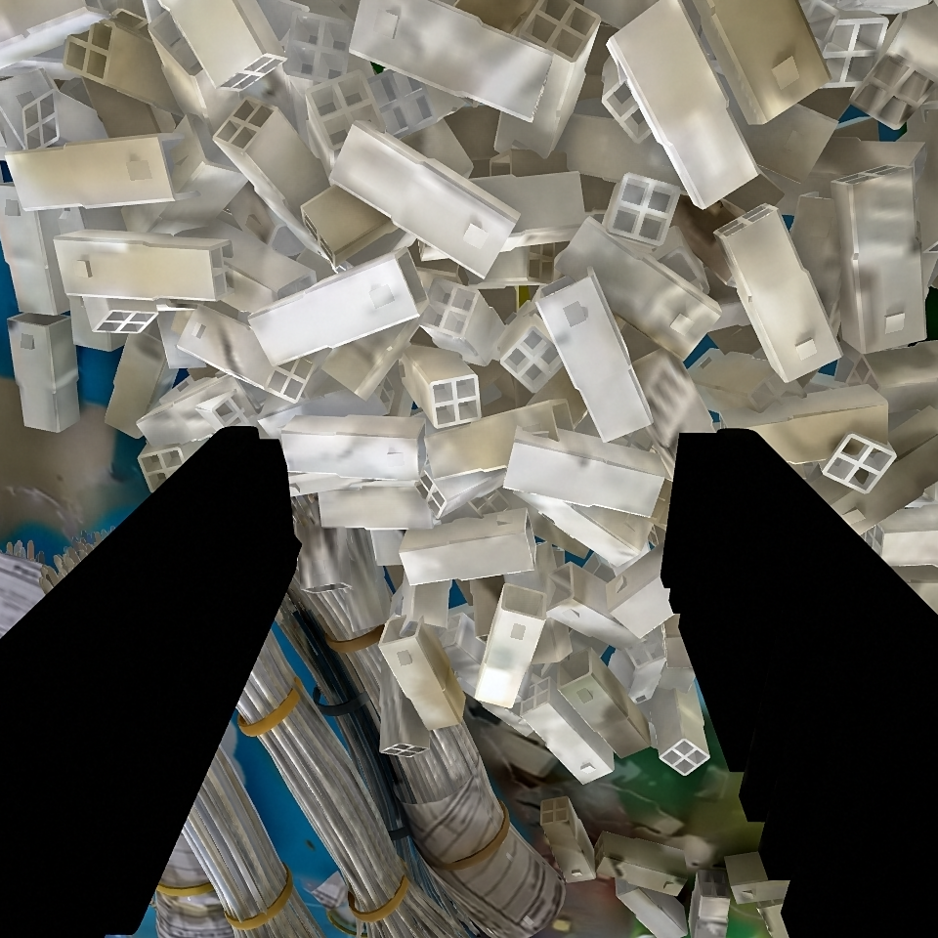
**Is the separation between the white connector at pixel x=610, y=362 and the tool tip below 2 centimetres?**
No.

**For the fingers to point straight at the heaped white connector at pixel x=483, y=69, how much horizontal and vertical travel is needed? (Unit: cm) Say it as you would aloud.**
Zero centimetres to the left and four centimetres up.

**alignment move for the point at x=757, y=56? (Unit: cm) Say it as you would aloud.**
Three centimetres to the right and four centimetres up.

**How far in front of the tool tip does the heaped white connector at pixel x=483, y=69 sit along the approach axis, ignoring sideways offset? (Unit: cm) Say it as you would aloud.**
Five centimetres.

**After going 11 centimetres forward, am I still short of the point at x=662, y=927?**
No.

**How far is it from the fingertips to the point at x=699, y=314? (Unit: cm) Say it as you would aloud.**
Six centimetres.

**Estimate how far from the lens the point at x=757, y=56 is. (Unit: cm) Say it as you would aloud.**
Nine centimetres.

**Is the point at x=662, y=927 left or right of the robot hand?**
Right.

